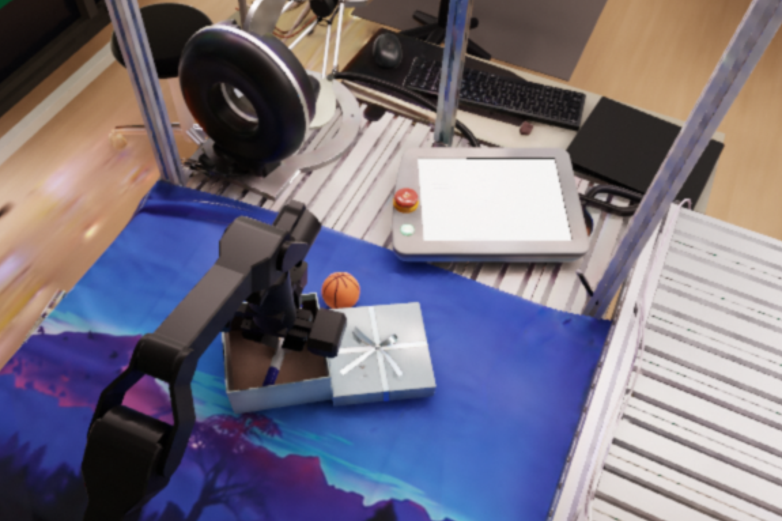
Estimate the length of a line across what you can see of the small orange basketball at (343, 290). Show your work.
Actual size ≈ 6.1 cm
Edge pixels: (320, 290), (360, 290)
Size in pixels = 360 - 320 = 40 px
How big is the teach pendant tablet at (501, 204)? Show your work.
Actual size ≈ 32.4 cm
Edge pixels: (393, 203), (580, 205)
Size in pixels = sqrt((580 - 393)^2 + (205 - 203)^2) = 187 px
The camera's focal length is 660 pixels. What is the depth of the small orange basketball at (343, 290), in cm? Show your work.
Depth = focal length * actual size / size in pixels = 660 * 6.1 / 40 = 100.6 cm
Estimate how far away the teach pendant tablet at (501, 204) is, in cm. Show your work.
Depth = focal length * actual size / size in pixels = 660 * 32.4 / 187 = 114.4 cm
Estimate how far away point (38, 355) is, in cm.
100.3
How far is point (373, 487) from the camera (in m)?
0.903
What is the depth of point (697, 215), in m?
1.089
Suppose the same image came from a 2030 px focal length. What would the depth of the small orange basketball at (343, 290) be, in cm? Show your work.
Depth = focal length * actual size / size in pixels = 2030 * 6.1 / 40 = 309.6 cm
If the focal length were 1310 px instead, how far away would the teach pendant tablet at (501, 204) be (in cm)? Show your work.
Depth = focal length * actual size / size in pixels = 1310 * 32.4 / 187 = 227.0 cm
